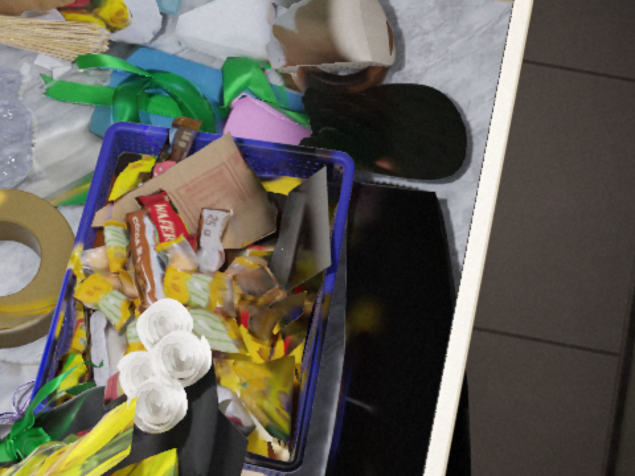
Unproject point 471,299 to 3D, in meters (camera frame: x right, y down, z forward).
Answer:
(0.100, 0.040, 1.511)

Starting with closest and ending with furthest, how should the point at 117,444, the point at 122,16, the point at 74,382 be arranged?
the point at 117,444
the point at 74,382
the point at 122,16

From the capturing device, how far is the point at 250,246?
213.4cm

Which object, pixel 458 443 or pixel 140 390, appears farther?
pixel 458 443

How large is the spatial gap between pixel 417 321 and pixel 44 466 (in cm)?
43.4

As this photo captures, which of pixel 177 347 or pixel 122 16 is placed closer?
pixel 177 347

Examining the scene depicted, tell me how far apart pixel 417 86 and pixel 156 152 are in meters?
0.265

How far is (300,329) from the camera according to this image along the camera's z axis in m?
2.117

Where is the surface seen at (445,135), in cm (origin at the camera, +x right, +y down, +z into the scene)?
(12.3, -9.9, 223.3)

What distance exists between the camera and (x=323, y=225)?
83.24 inches

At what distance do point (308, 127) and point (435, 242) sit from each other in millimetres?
187

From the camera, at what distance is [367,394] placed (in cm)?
208.8

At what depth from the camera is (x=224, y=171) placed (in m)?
2.143

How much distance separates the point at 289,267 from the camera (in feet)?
6.904

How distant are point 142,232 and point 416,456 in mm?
321

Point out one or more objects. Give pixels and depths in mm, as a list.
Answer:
- brown tape roll [322,78]: 2242 mm
- wrapped sweet [259,320]: 2076 mm
- large beige tape roll [36,224]: 2168 mm

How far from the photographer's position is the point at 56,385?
6.345 feet

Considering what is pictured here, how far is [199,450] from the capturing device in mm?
1845
